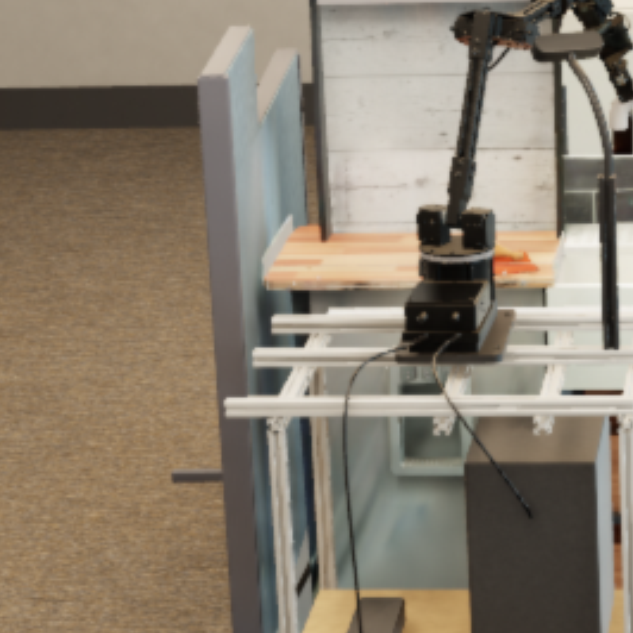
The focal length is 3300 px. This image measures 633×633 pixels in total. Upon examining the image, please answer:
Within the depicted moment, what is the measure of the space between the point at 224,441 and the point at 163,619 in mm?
440

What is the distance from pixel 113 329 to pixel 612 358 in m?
2.22

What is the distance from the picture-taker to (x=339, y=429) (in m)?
4.54

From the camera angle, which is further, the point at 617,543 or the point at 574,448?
the point at 617,543

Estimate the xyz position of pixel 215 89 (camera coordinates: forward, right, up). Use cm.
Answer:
(427.8, -13.1, 29.4)

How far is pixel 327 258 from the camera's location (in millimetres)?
4571

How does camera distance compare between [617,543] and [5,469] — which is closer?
[617,543]

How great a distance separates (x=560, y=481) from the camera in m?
3.96

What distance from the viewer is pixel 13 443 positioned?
556.1 centimetres

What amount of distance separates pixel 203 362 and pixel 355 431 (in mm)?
1440

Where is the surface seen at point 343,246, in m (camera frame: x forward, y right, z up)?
(4.627, 0.038, 0.098)

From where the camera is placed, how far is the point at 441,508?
14.912 ft

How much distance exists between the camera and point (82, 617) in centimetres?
477.6

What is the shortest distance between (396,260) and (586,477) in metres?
0.68

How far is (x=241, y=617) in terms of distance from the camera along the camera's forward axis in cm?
448.4

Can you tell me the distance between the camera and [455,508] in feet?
14.90

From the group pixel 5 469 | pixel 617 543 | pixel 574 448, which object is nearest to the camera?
pixel 574 448

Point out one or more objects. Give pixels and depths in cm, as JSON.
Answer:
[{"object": "tap spout", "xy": [617, 113], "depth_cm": 451.9}]
